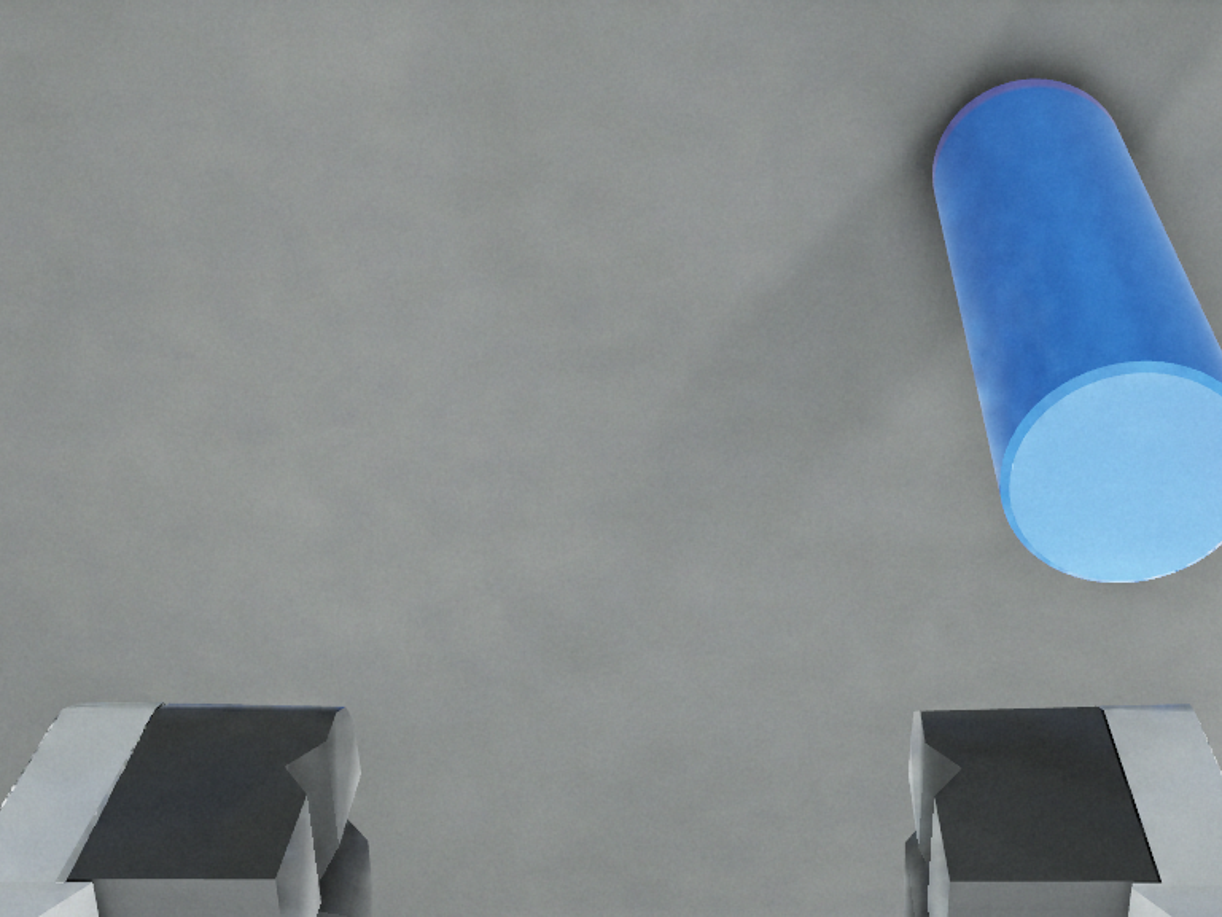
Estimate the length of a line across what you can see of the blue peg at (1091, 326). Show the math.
Actual size ≈ 1.6 cm
Edges: (975, 381), (1188, 281)
Size in pixels = √((1188 − 975)² + (381 − 281)²) = 235 px
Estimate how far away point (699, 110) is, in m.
0.153
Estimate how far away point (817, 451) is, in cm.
17.1
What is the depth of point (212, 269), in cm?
16.1
